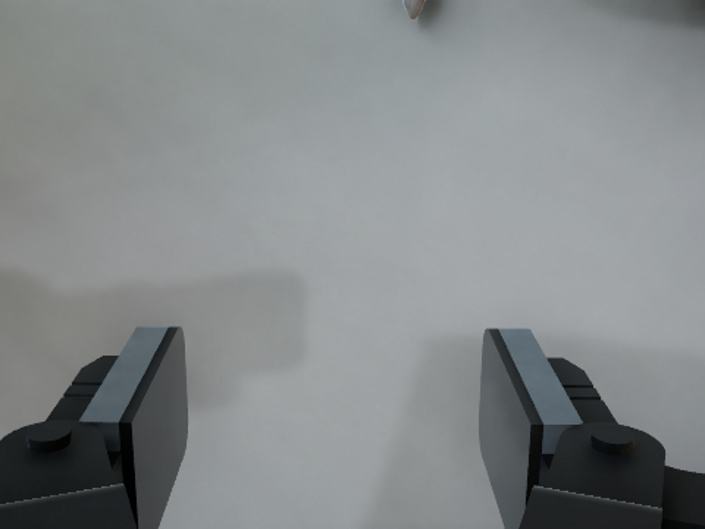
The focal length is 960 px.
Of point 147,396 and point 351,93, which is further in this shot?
point 351,93

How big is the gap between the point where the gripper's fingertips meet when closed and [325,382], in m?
0.055

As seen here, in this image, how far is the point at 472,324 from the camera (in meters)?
0.204

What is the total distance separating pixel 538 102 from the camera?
0.625 ft

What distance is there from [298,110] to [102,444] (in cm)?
9.6

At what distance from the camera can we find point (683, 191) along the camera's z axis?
7.72 inches

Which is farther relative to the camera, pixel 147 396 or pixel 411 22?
pixel 411 22

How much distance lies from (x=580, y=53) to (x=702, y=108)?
27mm

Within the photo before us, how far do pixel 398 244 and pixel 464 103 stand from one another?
0.032 m

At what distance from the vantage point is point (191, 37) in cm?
18.6

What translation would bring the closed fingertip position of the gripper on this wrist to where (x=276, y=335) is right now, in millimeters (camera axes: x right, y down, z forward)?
(-13, -5, 51)

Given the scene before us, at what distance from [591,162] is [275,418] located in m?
0.086

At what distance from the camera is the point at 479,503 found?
217 millimetres

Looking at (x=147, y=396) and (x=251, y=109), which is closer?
(x=147, y=396)

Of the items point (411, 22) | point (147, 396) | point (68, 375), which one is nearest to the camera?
point (147, 396)

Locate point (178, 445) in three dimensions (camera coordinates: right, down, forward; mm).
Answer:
(-27, 29, 151)

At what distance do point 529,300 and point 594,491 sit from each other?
10.3cm

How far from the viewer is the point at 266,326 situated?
8.03 inches

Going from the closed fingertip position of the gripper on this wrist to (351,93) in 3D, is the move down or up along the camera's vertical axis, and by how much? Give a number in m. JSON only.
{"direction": "up", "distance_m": 0.054}

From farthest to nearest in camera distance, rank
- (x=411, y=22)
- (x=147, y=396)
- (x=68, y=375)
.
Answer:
(x=68, y=375) > (x=411, y=22) > (x=147, y=396)

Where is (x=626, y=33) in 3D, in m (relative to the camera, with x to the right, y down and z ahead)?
(0.053, -0.045, 0.187)

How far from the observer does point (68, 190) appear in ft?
0.640

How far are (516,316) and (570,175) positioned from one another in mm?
32

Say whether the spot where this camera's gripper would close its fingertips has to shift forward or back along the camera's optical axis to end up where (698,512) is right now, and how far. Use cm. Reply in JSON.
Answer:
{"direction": "back", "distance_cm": 4.6}

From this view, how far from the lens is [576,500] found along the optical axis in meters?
0.091

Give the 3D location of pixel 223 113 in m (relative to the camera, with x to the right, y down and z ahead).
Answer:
(-0.026, -0.030, 0.191)

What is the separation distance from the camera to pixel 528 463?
121 mm
